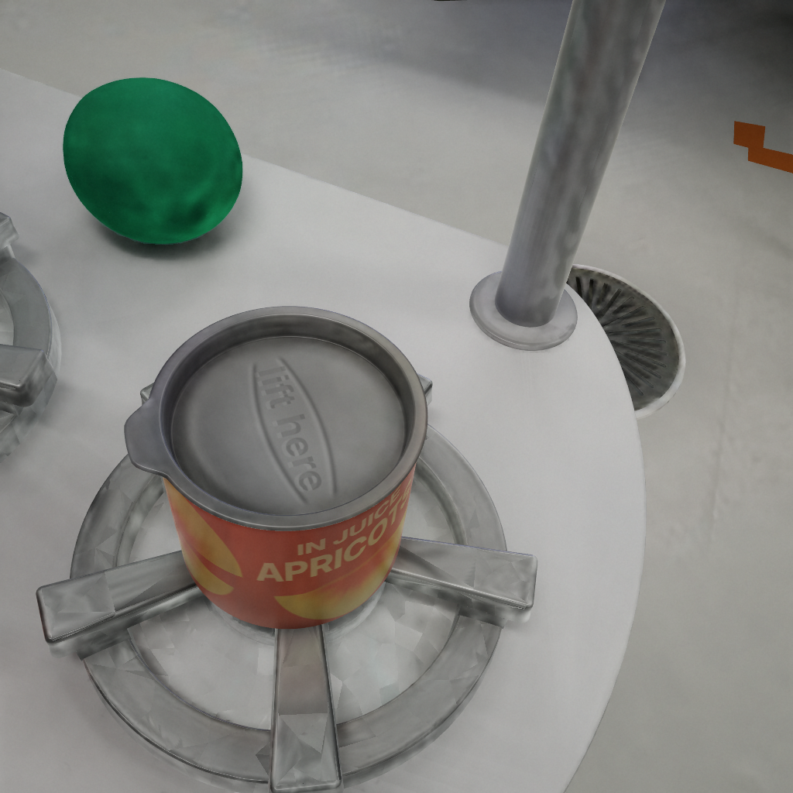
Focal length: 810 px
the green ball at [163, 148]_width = 6.5 cm
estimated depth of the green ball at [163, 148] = 29.1 cm
